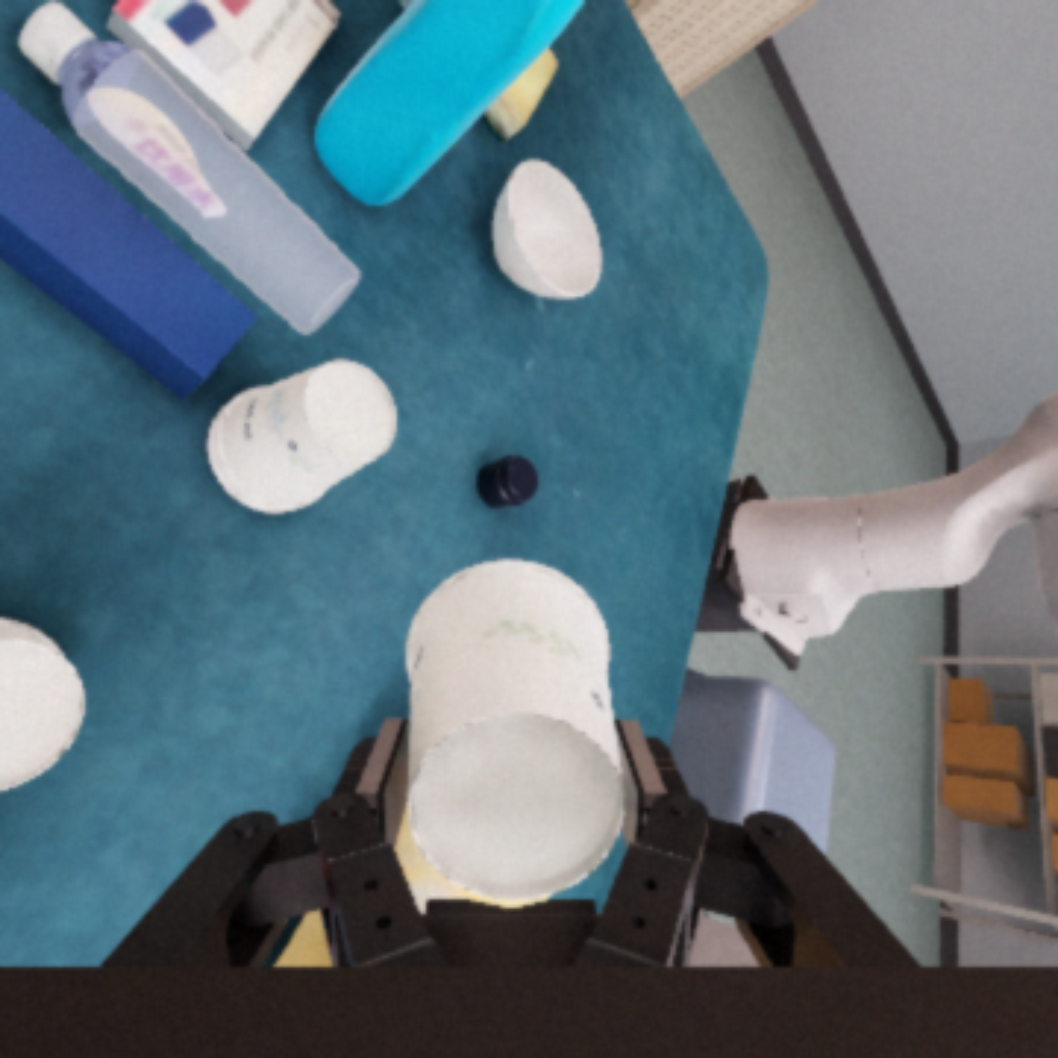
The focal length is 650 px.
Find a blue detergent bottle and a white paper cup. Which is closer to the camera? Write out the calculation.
Blue detergent bottle: at (407, 69), depth ≈ 38.3 cm
White paper cup: at (486, 633), depth ≈ 18.7 cm
Depths: 18.7 < 38.3
Closer: white paper cup
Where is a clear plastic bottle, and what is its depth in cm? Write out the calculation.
Position in the image: (301, 265)
Edge pixels: (170, 214), (237, 147)
Size in pixels = sqrt((237 - 170)^2 + (214 - 147)^2) = 95 px
True size ≈ 5.2 cm
Distance from the camera = focal length * true size / size in pixels = 650 * 5.2 / 95 = 35.6 cm
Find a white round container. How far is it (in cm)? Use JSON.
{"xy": [533, 248], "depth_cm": 59.7}
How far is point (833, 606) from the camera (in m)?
0.758
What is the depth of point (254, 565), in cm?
38.4
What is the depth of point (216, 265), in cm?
39.3
